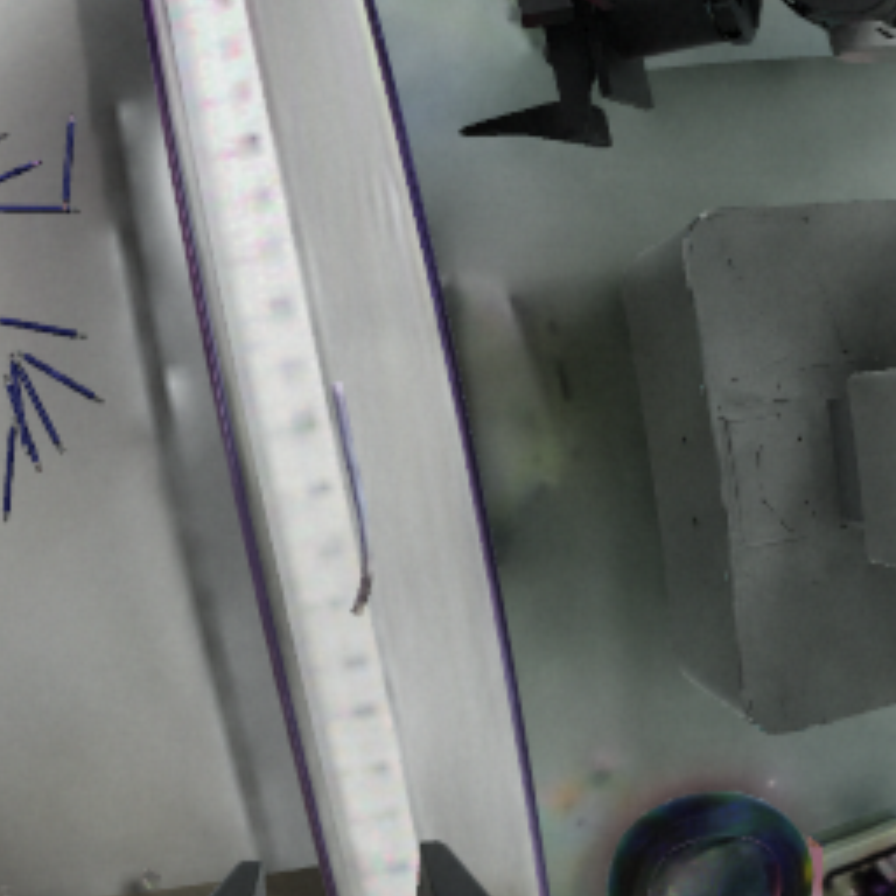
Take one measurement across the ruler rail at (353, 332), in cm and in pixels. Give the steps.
Physical size ≈ 4.1 cm
Endpoints: (207, 362), (447, 314)
Size in the image = √((447 − 207)² + (362 − 314)²) = 245 px
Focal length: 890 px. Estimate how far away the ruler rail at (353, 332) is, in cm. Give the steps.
Depth = focal length × physical size ÷ size in the image = 890 × 4.1 ÷ 245 = 14.9 cm
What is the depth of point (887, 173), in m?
0.940
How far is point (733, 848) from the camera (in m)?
1.011
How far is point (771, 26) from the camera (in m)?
0.745
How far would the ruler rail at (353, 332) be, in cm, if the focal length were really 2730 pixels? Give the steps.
Depth = focal length × physical size ÷ size in the image = 2730 × 4.1 ÷ 245 = 45.7 cm
